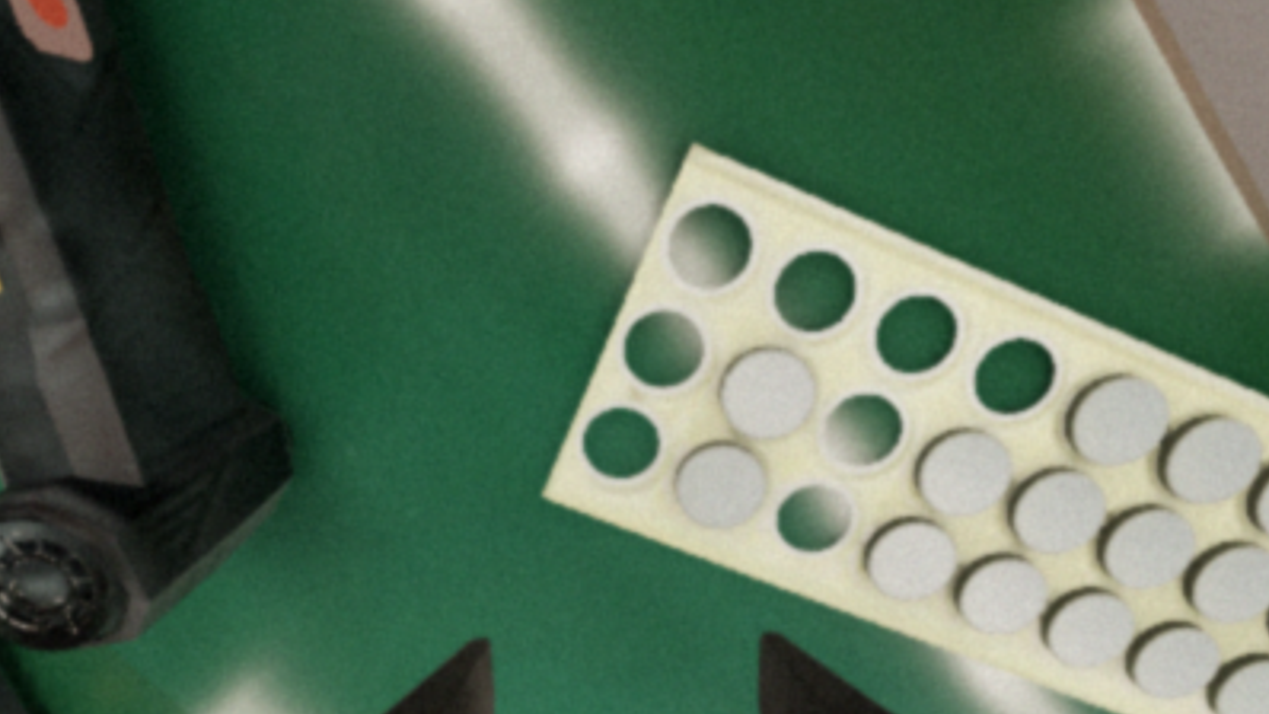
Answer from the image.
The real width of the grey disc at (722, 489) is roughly 2.7 cm.
